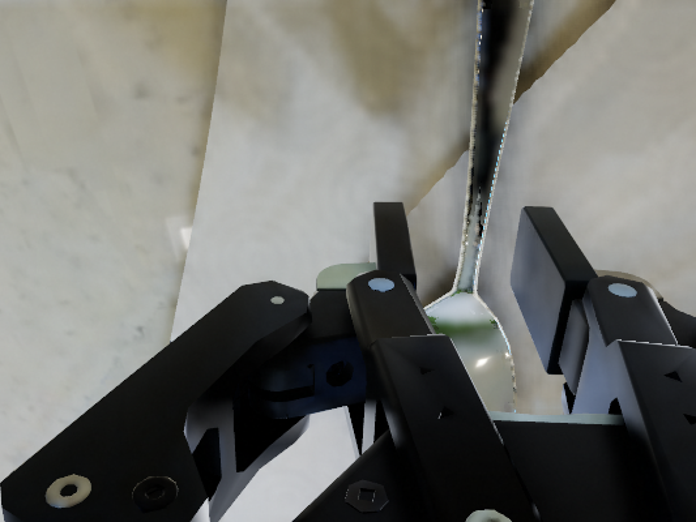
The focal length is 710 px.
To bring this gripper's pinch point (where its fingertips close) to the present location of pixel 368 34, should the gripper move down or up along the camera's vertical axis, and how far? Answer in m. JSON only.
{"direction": "up", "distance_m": 0.051}

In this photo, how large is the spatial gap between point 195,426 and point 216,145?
106 mm

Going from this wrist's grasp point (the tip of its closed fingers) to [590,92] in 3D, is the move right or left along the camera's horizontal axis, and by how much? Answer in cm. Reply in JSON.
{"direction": "right", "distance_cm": 3.3}

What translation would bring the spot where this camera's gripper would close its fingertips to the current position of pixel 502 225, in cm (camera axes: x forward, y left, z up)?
(2.3, -1.6, 0.5)

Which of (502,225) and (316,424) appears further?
(316,424)

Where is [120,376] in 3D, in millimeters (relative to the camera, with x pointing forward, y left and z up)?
(226, 73, -37)

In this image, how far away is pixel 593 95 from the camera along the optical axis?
17.5 centimetres

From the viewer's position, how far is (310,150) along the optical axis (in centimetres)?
18.7

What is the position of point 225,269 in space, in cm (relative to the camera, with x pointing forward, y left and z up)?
(20.5, 3.6, -0.2)

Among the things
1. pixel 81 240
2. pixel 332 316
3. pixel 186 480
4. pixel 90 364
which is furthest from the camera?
pixel 90 364

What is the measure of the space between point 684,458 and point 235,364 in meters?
0.060

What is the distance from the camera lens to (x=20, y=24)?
175 millimetres

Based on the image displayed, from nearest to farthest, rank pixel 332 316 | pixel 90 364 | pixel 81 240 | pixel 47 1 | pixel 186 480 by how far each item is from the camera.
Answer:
pixel 186 480 < pixel 332 316 < pixel 47 1 < pixel 81 240 < pixel 90 364

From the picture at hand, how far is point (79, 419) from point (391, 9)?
12.2 cm

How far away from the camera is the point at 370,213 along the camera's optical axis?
0.195 meters

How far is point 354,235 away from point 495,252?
0.039 meters

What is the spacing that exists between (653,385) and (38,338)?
185 millimetres

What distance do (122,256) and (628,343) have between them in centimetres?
14.8

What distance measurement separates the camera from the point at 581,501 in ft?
0.281

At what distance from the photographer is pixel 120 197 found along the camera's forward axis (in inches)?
7.74

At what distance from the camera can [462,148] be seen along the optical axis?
18.6 cm

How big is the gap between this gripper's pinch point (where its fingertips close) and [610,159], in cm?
4.8

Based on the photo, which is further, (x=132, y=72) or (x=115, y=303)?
(x=115, y=303)

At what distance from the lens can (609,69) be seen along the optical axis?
6.78 inches

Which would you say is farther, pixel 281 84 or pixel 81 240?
pixel 81 240

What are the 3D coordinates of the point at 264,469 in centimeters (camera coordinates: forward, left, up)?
(22.9, 2.7, -6.7)

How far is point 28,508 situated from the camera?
0.255 feet
